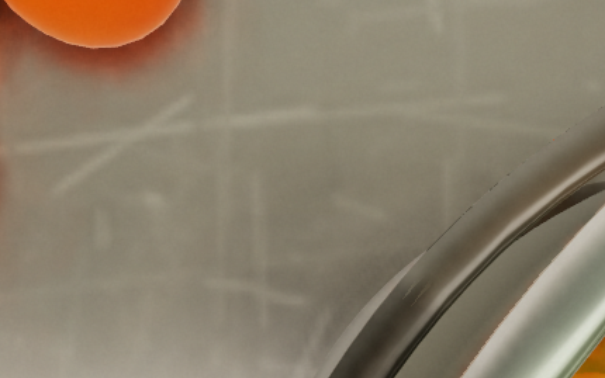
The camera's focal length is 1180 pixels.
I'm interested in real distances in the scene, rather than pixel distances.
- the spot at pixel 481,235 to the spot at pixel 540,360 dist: 1.6 inches
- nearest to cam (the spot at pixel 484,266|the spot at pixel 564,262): The spot at pixel 564,262
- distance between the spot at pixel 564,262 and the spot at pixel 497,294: 1.8 inches
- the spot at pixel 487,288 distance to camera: 4.8 inches
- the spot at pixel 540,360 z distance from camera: 2.6 inches
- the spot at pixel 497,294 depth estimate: 4.4 inches
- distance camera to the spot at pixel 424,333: 4.2 inches
